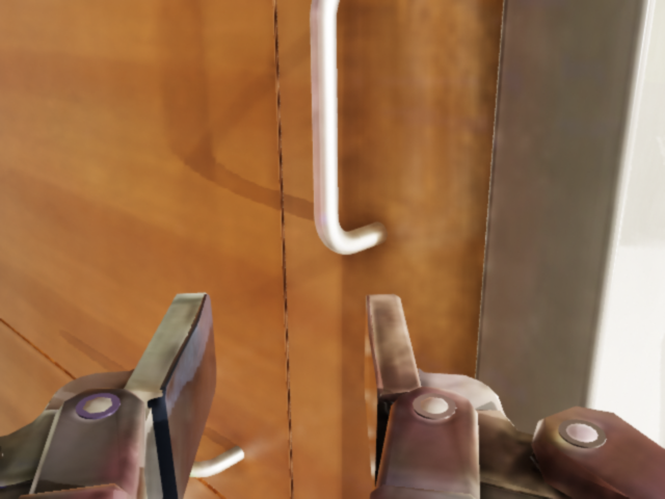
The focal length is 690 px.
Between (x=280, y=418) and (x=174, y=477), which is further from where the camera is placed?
(x=280, y=418)

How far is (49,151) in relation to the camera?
1.603 feet

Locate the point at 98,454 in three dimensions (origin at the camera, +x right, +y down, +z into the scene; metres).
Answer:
(-0.029, 0.025, 0.084)

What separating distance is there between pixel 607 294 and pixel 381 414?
0.377 feet

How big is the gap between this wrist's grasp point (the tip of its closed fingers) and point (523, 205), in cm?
9.6

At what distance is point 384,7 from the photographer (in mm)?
247

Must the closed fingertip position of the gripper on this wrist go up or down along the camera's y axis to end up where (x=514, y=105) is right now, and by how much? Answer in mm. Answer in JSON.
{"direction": "up", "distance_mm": 59}

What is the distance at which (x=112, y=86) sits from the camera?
15.78 inches

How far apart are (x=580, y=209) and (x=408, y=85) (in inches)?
3.34

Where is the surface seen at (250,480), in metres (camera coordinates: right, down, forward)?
(-0.048, 0.136, 0.404)

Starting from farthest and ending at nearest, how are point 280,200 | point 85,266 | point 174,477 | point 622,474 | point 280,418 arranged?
1. point 85,266
2. point 280,418
3. point 280,200
4. point 174,477
5. point 622,474

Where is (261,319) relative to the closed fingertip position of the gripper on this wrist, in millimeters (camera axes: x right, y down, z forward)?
(-28, 18, 212)

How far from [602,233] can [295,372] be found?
192mm

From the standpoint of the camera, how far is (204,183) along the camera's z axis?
359 millimetres

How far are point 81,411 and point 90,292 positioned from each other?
432 mm

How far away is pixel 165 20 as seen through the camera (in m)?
0.346

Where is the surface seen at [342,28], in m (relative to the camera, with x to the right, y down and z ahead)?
(0.004, -0.085, 0.264)

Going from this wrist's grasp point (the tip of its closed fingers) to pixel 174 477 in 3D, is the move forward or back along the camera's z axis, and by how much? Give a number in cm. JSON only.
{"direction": "back", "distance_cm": 3.4}

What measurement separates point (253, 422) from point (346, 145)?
0.599 ft

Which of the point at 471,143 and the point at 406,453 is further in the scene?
the point at 471,143

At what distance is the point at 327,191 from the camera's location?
0.804 feet

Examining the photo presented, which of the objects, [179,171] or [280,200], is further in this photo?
[179,171]

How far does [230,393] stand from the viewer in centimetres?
39.5

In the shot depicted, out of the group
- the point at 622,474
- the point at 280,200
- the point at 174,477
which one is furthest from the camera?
the point at 280,200

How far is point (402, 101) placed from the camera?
252mm

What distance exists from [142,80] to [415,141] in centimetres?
18.9

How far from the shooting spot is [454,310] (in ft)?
0.852
